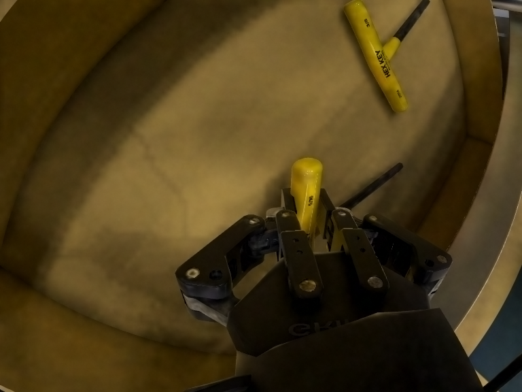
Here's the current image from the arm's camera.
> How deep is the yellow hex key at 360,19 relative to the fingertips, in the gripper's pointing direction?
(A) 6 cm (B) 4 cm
(B) 4 cm
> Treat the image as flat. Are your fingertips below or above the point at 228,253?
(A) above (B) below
(A) above
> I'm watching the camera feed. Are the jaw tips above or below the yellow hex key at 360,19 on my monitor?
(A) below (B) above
(A) below
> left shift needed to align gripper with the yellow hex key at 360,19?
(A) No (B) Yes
(A) No
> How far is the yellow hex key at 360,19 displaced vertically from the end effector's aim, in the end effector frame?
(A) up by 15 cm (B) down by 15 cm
(A) up by 15 cm
